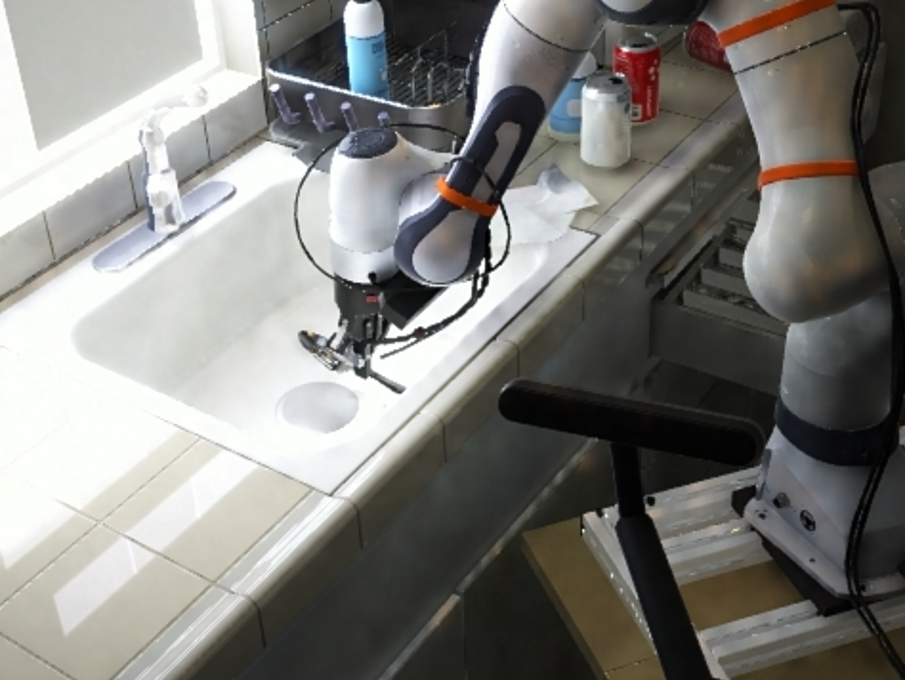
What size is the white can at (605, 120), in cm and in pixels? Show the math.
Real size ~ 13.0 cm
Edges: (604, 169), (608, 72)
Size in the image = sqrt((608 - 604)**2 + (169 - 72)**2) = 97 px
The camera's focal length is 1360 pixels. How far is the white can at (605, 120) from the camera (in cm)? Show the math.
Depth = focal length * real size / size in the image = 1360 * 13.0 / 97 = 182.3 cm
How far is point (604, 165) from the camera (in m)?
1.848
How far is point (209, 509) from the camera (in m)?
1.356
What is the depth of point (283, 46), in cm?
202.8
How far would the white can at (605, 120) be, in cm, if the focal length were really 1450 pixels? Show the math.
Depth = focal length * real size / size in the image = 1450 * 13.0 / 97 = 194.3 cm
